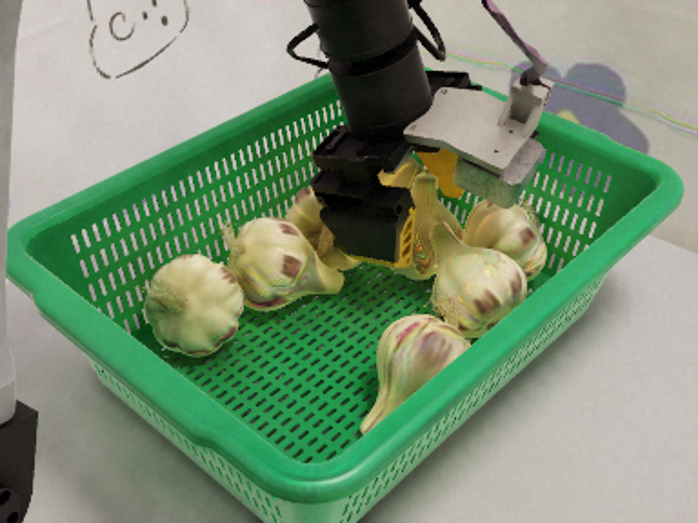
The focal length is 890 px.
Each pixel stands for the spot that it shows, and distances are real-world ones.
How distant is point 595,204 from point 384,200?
6.05 inches

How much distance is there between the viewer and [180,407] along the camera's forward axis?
16.00 inches

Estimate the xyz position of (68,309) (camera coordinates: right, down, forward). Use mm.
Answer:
(-144, 25, 458)

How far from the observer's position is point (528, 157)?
533 millimetres

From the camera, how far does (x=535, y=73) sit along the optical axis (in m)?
0.494

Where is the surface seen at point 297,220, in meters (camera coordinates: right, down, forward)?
(-0.036, -0.028, 0.621)

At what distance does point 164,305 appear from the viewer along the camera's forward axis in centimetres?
55.3

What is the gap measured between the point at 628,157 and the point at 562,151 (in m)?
0.047

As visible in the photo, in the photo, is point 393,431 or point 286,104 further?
point 286,104

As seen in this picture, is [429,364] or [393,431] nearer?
[393,431]

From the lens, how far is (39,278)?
0.477 metres

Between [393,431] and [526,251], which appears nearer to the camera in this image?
[393,431]

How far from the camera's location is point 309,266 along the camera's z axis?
0.597 meters

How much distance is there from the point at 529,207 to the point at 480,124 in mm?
116

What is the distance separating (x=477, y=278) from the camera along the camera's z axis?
55.1cm

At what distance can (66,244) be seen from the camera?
53.3 centimetres

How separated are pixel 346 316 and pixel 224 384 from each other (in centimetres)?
10.0
